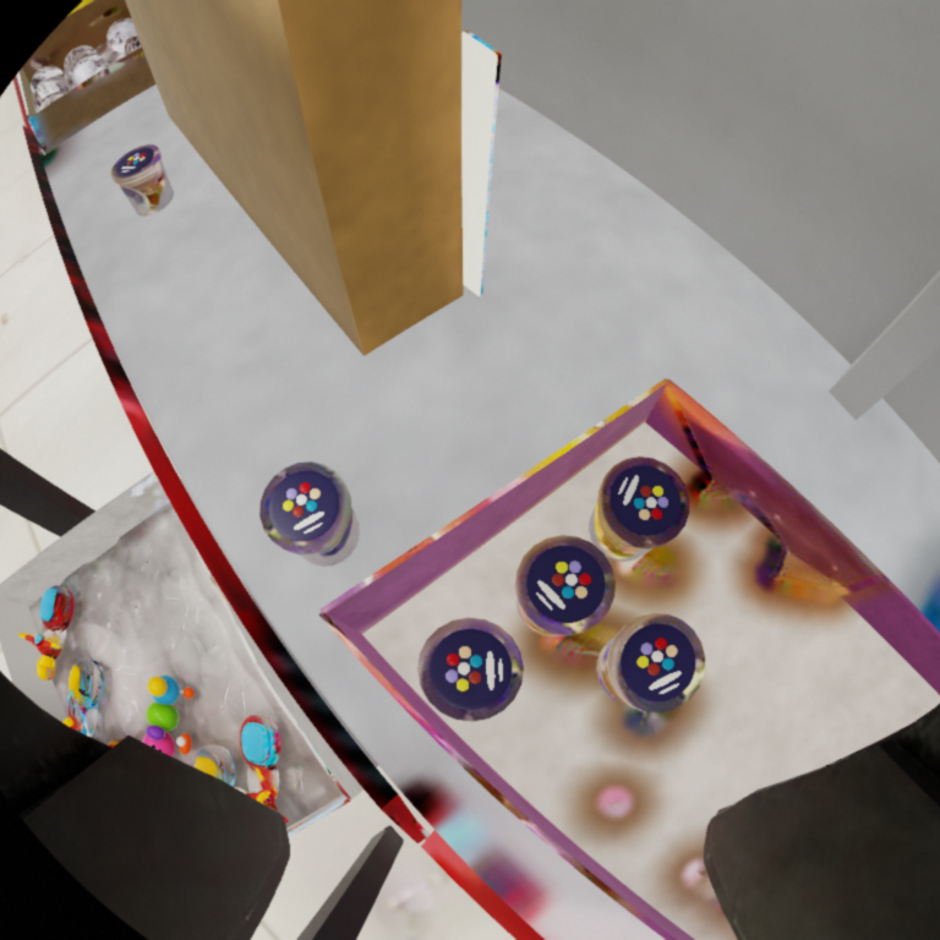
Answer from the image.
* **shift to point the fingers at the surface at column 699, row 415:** 113 millimetres to the right and 82 millimetres up.
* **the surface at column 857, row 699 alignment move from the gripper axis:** 222 millimetres to the right and 90 millimetres down.
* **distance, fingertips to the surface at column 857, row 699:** 314 millimetres.
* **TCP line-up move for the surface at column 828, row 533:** 186 millimetres to the right and 17 millimetres up.
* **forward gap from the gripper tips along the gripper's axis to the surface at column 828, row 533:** 204 millimetres.
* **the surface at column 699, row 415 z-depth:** 314 millimetres.
